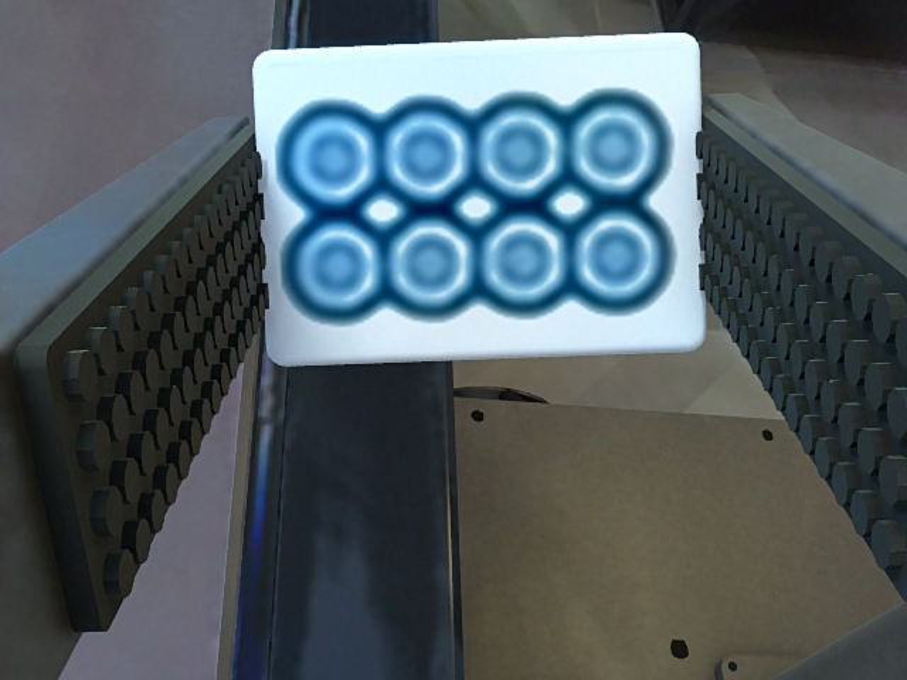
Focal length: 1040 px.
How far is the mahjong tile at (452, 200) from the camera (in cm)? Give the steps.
True size ≈ 5.0 cm
Edges: (263, 207), (697, 191)
Apparent size = sqrt((697 - 263)^2 + (207 - 191)^2) = 434 px
Distance from the camera = focal length * true size / apparent size = 1040 * 5.0 / 434 = 12.0 cm
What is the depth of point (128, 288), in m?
0.075
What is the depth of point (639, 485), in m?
0.752
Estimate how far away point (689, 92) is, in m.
0.118
